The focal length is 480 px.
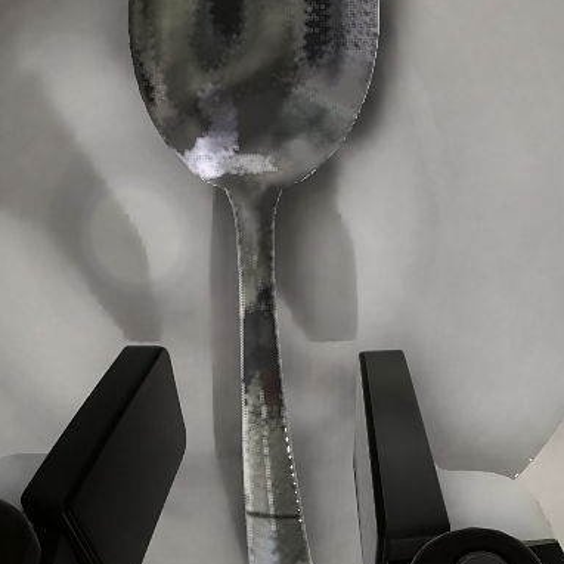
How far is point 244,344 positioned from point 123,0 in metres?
0.062

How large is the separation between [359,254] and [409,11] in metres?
0.042

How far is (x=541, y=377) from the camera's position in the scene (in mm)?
73

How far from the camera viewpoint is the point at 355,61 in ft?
0.212

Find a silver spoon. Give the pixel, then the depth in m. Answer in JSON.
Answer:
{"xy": [275, 90], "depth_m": 0.072}

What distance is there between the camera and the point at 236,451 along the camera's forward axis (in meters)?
0.101

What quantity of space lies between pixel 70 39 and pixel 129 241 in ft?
0.129

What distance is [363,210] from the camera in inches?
3.14

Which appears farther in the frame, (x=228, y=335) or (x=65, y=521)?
(x=228, y=335)

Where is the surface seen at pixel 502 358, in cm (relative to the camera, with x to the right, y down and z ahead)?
(3.8, 1.3, 7.6)

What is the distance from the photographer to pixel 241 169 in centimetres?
7.2

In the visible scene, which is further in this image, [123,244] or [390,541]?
[123,244]

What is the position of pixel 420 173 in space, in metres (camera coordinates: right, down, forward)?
(0.022, -0.018, 0.075)

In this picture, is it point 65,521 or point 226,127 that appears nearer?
point 65,521

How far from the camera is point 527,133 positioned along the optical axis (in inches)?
2.45

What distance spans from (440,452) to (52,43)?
106 millimetres

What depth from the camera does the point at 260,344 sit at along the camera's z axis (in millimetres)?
73

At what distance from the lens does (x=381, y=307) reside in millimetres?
86
